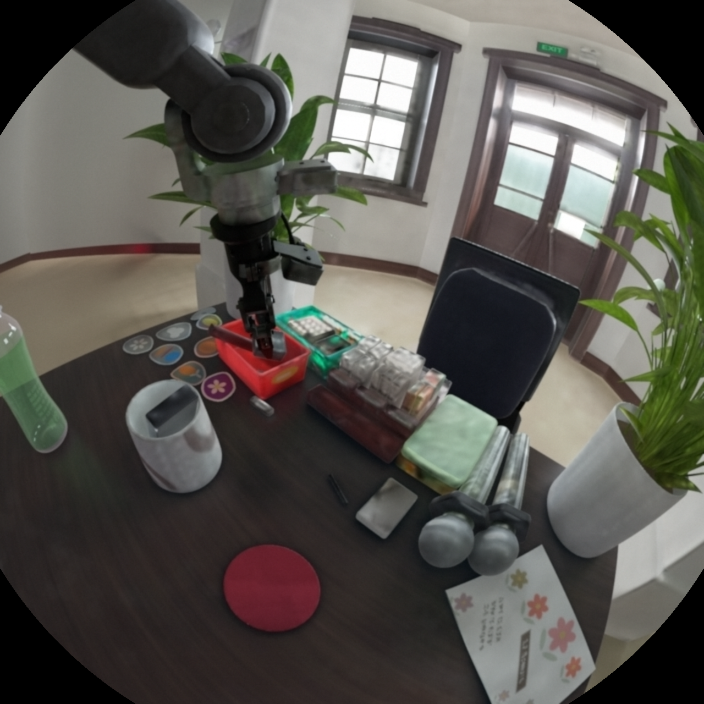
Tell me how far it is between the printed paper leaflet at (x=535, y=609) and the potted plant at (x=620, y=476). A rough figure will do. I get 17 centimeters.
For this image, determine the depth of the printed paper leaflet at (x=535, y=609). A rough figure will do. Its depth is about 17 centimeters.
What's the camera depth reading for pixel (x=249, y=251)? A rough figure will do. About 25 centimeters.
